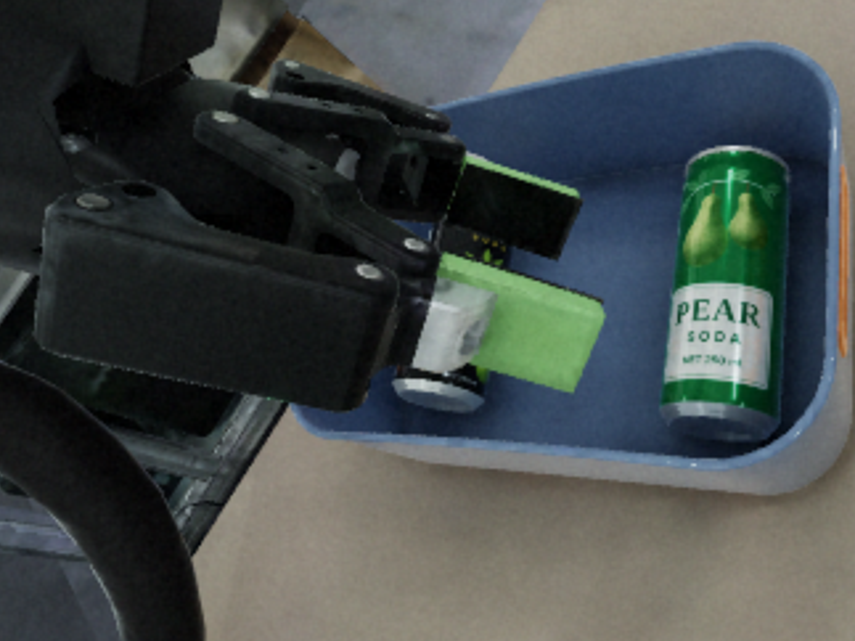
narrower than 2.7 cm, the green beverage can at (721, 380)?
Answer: no
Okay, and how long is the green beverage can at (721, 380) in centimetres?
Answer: approx. 13.8 cm
